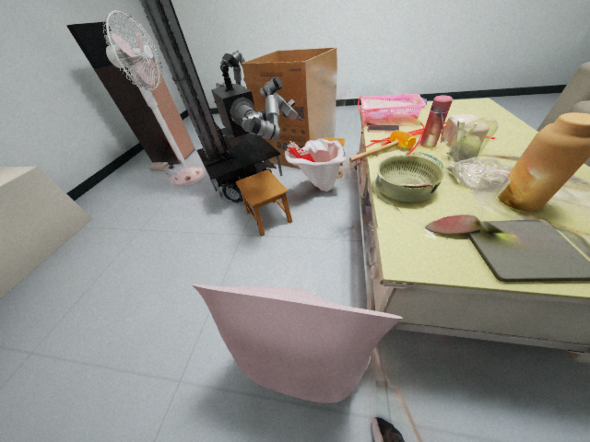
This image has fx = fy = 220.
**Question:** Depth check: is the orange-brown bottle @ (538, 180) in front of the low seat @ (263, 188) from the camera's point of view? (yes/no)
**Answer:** yes

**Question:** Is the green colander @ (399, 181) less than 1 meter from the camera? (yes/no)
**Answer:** yes

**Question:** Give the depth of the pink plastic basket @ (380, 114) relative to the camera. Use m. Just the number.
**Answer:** 1.22

